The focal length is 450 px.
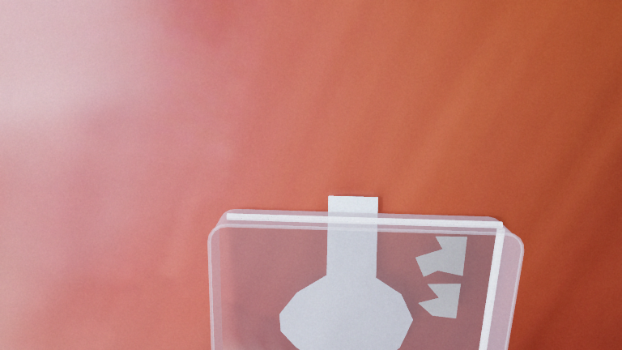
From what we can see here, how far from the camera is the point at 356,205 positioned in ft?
0.351

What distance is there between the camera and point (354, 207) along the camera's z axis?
10.7 centimetres

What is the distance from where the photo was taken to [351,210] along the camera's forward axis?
4.23 inches

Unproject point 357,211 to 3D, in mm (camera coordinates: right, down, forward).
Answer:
(11, 9, 107)

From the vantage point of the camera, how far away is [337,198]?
10.7 centimetres

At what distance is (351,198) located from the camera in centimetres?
10.7

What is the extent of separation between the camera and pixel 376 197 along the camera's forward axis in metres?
0.106

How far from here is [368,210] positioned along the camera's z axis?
0.352ft

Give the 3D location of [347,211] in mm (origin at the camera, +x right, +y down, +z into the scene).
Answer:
(9, 9, 107)

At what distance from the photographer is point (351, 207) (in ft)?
0.352

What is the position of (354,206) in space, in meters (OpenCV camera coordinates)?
(0.010, 0.007, 0.107)

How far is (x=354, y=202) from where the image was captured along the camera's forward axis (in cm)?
10.7
